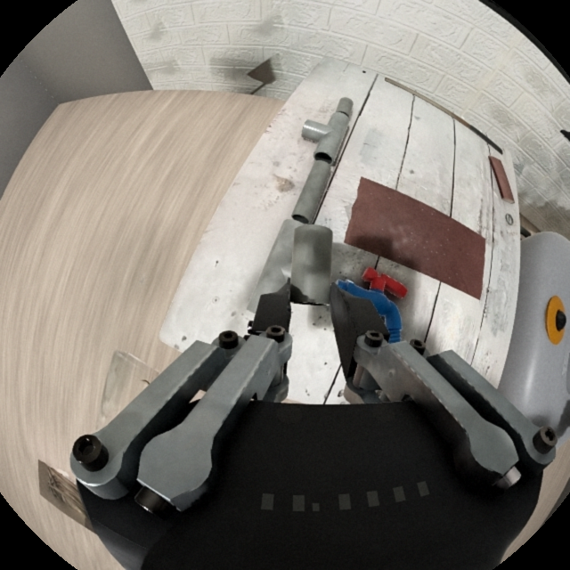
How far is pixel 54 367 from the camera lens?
0.465m

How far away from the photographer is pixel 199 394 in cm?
47.5

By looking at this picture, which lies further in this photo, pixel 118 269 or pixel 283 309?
pixel 118 269

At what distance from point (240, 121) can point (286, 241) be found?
57.4cm

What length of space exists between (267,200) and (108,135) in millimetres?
808

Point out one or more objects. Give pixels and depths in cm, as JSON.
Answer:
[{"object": "brown sandpaper sheet", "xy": [426, 251], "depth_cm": 26.0}, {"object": "brown sanding block", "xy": [497, 166], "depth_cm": 28.2}, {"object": "long flat blade", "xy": [466, 125], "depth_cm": 30.1}, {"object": "grey tee fitting", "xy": [335, 128], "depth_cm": 25.4}]

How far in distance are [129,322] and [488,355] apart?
2.291 feet

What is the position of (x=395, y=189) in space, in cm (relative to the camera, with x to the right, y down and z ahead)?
(14.2, -12.2, 27.2)

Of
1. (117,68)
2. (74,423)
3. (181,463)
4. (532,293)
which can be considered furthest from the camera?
(117,68)

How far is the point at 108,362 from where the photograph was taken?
47.7 centimetres

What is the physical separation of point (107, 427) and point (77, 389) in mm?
751

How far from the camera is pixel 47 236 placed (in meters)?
0.525

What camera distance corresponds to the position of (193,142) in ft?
1.869

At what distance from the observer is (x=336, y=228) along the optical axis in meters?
0.262

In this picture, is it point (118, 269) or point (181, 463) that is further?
point (118, 269)

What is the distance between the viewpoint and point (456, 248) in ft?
0.861

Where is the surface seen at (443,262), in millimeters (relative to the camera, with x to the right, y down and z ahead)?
(199, -28, 259)

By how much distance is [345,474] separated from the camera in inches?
1.20
